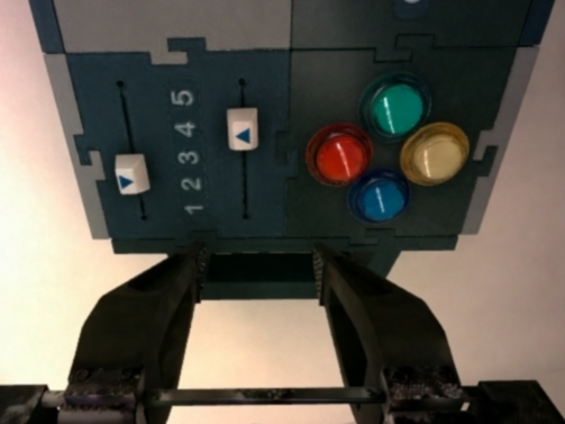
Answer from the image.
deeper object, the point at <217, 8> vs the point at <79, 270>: point at <79, 270>
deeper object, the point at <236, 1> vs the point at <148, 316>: point at <236, 1>
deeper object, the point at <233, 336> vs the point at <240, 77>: point at <233, 336>
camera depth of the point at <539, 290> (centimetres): 37
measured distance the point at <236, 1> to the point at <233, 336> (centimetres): 30
